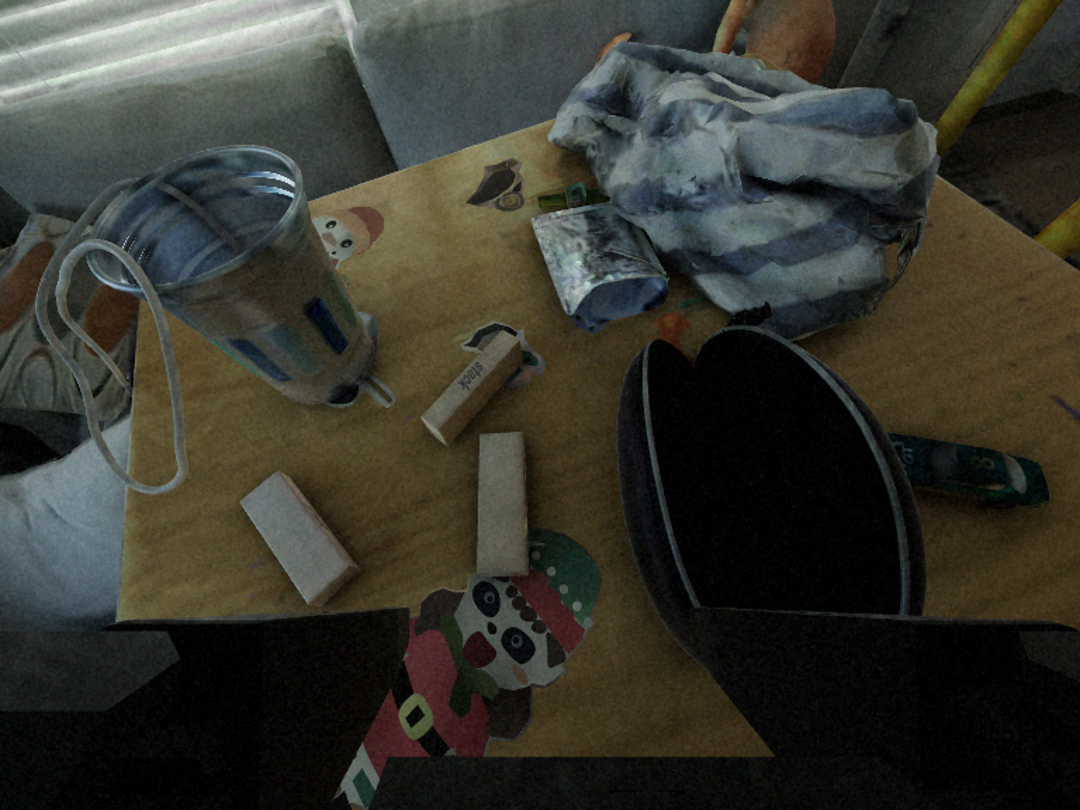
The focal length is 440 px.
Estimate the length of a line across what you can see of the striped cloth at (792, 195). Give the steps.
Physical size ~ 26.9 cm
Edge pixels: (565, 101), (918, 248)
Apparent size = sqrt((918 - 565)**2 + (248 - 101)**2) = 382 px
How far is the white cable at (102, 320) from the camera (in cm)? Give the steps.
Physical size ~ 13.7 cm
Edge pixels: (81, 216), (137, 490)
Apparent size = sqrt((137 - 81)**2 + (490 - 216)**2) = 280 px
Depth = focal length * physical size / apparent size = 440 * 13.7 / 280 = 21.5 cm
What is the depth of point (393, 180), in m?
0.400
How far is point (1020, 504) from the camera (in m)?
0.209
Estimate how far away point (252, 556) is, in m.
0.249
